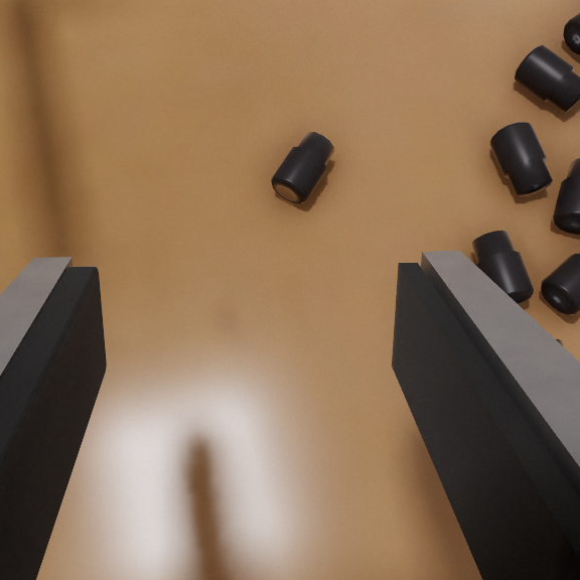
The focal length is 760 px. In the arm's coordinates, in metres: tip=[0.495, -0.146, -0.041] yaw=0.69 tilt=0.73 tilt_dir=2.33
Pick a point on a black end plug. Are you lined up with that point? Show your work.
Black end plug: pixel (559, 88)
Spot straight below the gripper: (264, 415)
Offset right in the image ≈ 0.058 m
Offset up in the image ≈ 0.061 m
Image right, in the arm's axes = (cos(yaw), sin(yaw)) = (cos(0.69), sin(0.69)) = (0.771, 0.637)
Image up, in the arm's axes = (-sin(yaw), cos(yaw)) = (-0.637, 0.771)
Move = offset right * image right + offset up * image up = 0.058 * (0.771, 0.637) + 0.061 * (-0.637, 0.771) = (0.006, 0.084) m
Target = tip + move = (0.495, -0.146) + (0.006, 0.084) = (0.501, -0.062) m
Distance to move = sqrt(0.006^2 + 0.084^2) = 0.084 m
Lined up (within 0.02 m)? 0.084 >= 0.02, so no
